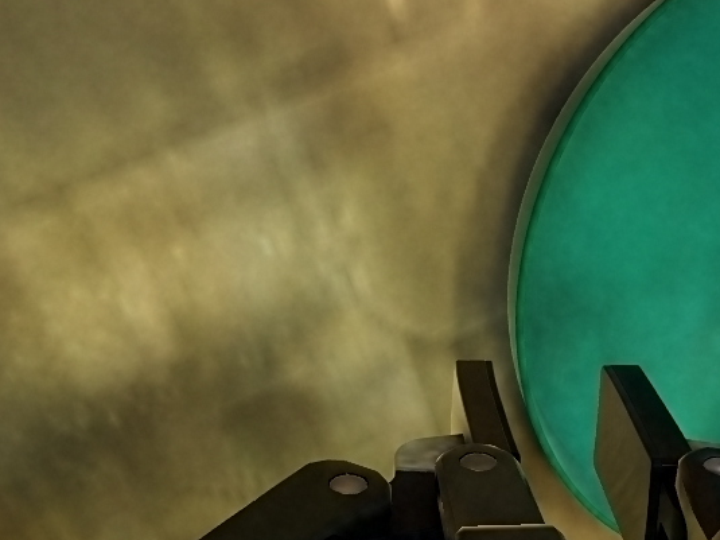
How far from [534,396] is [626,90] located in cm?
8.6

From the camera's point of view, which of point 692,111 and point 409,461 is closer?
point 409,461

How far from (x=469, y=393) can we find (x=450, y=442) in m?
0.012

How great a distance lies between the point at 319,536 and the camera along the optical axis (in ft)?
0.359

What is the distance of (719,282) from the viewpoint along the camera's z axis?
26.7 cm

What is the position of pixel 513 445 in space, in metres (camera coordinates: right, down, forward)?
(0.023, 0.026, 0.136)

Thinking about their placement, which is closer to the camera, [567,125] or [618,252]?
[567,125]

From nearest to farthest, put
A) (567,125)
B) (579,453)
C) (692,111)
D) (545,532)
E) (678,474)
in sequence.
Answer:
1. (545,532)
2. (678,474)
3. (567,125)
4. (692,111)
5. (579,453)

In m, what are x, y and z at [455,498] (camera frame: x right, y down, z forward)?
(0.012, 0.029, 0.116)

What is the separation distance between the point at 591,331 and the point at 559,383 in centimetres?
1.7

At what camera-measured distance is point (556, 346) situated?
25.8 centimetres

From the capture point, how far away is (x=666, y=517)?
0.130 m

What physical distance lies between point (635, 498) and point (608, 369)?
0.090 feet

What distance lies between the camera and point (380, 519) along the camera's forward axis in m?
0.117

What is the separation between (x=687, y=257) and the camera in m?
0.262

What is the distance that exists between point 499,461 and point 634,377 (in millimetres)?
46

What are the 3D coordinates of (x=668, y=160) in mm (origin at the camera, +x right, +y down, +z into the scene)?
(84, -30, 251)

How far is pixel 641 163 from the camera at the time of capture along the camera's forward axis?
9.79 inches

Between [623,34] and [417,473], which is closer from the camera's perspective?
[417,473]

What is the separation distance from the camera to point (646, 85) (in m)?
0.242

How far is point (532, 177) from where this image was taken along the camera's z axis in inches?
9.16

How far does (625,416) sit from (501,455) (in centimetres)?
3.3

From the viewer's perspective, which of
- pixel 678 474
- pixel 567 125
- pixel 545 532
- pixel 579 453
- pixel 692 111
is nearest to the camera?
pixel 545 532
